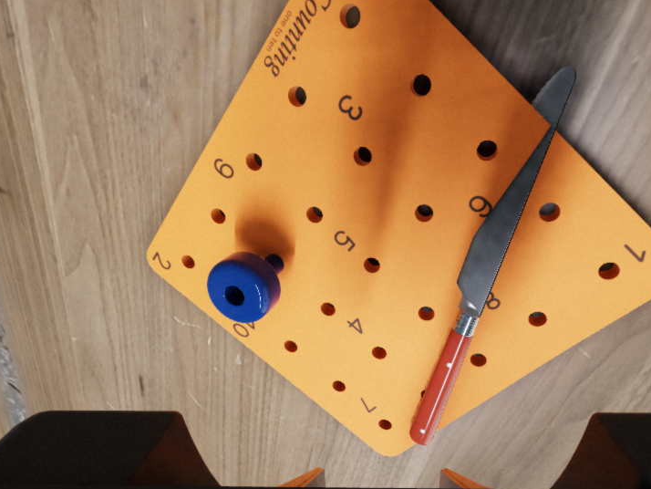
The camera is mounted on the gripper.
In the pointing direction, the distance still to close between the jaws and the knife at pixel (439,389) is 8 centimetres.
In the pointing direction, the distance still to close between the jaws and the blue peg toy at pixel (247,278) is 6 centimetres.
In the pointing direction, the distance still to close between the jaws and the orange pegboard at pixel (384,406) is 10 centimetres.
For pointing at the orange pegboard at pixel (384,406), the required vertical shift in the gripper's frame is down.
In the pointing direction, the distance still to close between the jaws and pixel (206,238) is 11 centimetres.
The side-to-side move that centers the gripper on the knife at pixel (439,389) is 3 centimetres right.
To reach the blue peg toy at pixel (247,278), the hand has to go left.
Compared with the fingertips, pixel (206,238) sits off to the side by 10 centimetres left.
